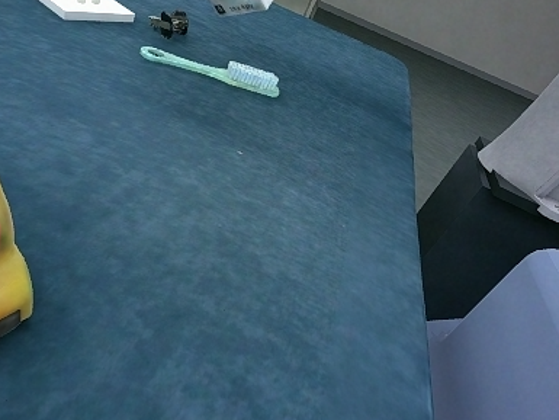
Could you estimate how far the white rectangular plate at (60, 2) is from the camera? I need it in centimetres.
It's roughly 47.1 cm from the lens.
Which has the lower depth value, point (201, 407) or point (92, 29)?
point (201, 407)
Along the viewing direction, how far away is point (196, 324)? I need it in centimetres.
The depth is 22.2 cm.
